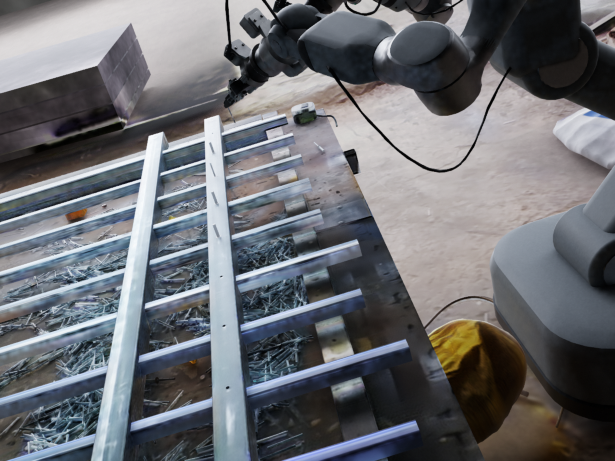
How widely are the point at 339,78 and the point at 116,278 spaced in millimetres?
490

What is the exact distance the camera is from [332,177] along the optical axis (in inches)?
55.45

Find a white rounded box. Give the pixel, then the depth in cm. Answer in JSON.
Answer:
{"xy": [301, 110], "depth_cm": 170.5}

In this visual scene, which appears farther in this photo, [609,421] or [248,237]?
[609,421]

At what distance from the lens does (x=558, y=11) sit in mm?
1242

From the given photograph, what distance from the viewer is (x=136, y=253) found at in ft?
3.806

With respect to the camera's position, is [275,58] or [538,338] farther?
[538,338]

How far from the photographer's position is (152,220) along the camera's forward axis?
1259 mm

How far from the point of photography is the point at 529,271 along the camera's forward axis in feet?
5.499

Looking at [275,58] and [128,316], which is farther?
[275,58]

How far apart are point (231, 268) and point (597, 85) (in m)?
0.816

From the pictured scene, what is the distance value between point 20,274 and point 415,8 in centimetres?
106.5

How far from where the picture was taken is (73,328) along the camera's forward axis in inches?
40.36

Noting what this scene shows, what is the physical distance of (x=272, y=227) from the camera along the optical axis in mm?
1129

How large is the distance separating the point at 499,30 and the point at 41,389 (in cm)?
79.5

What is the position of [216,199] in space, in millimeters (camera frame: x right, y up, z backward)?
(-165, 57, -1262)

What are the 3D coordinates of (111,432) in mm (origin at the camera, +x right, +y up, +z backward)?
(-224, -231, -790)

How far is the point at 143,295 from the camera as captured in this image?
1.039m
